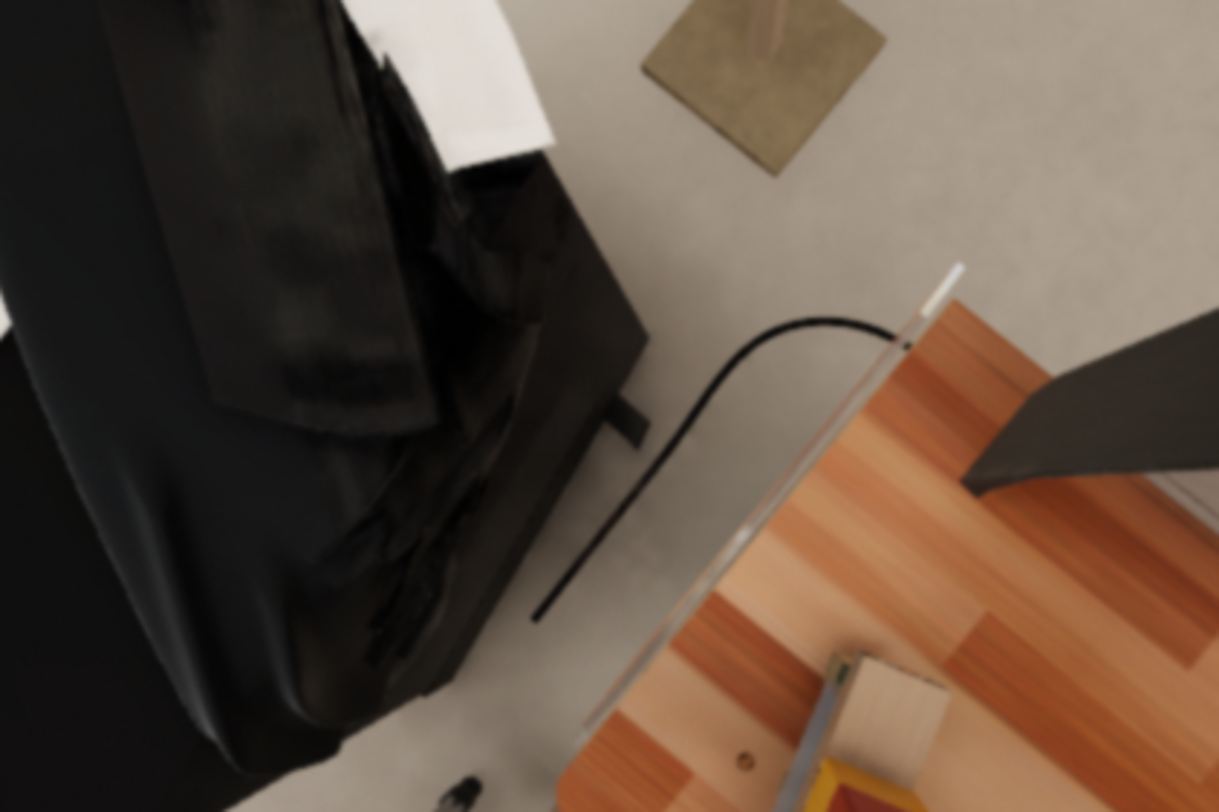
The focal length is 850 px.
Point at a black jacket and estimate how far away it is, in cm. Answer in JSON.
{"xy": [296, 437], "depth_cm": 35.5}
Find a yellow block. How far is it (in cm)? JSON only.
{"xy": [830, 772], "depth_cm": 24.3}
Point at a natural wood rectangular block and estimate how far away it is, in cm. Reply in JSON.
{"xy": [876, 715], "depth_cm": 25.8}
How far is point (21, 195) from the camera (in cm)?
36.1
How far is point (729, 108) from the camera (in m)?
0.866
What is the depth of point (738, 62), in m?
0.867
